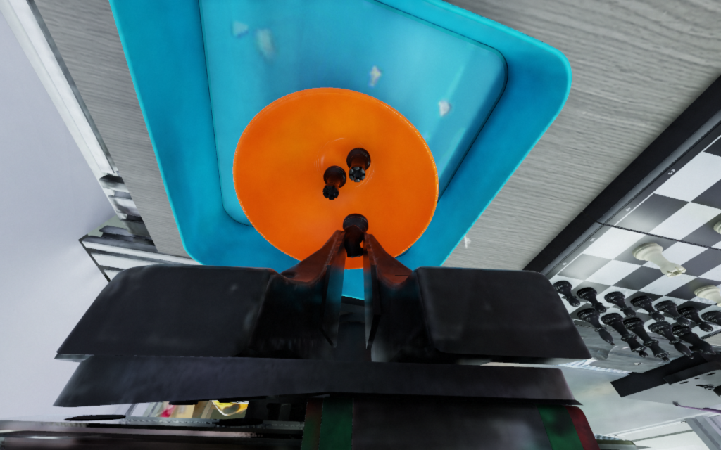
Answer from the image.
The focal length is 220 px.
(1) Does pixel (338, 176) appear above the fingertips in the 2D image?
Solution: Yes.
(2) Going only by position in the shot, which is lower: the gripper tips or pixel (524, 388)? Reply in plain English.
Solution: Pixel (524, 388) is lower in the shot.
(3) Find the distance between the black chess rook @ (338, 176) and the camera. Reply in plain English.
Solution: The black chess rook @ (338, 176) appears at a camera distance of 16.4 centimetres.
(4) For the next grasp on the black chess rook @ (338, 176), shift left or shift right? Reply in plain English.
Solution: With respect to the fingers, the black chess rook @ (338, 176) is located on the left.
